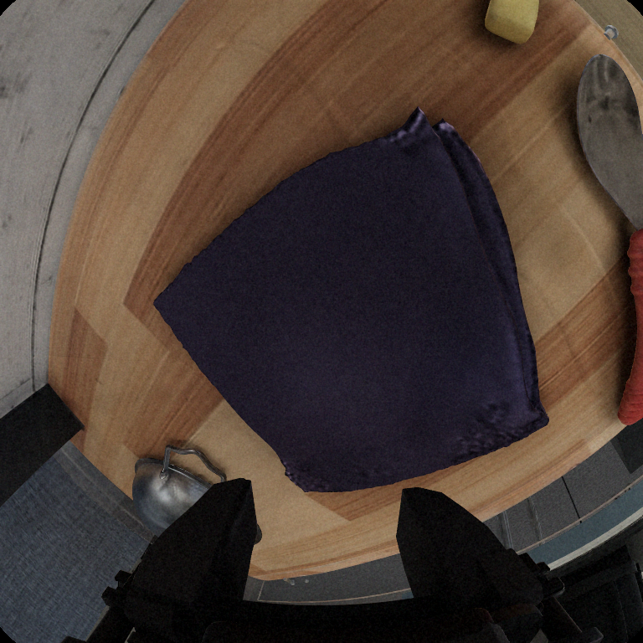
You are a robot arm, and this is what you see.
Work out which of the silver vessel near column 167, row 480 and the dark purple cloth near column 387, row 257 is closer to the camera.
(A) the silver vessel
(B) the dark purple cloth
(B) the dark purple cloth
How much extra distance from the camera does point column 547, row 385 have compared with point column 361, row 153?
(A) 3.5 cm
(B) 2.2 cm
(B) 2.2 cm
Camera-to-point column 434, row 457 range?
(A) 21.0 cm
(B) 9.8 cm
(B) 9.8 cm
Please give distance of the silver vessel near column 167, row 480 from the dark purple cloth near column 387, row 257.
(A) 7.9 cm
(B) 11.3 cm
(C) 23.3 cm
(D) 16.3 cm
(D) 16.3 cm
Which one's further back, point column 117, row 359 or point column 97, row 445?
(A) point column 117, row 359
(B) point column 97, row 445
(B) point column 97, row 445
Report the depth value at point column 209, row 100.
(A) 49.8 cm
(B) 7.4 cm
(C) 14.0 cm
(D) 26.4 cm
(B) 7.4 cm
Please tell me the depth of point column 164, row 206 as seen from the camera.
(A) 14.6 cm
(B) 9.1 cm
(B) 9.1 cm
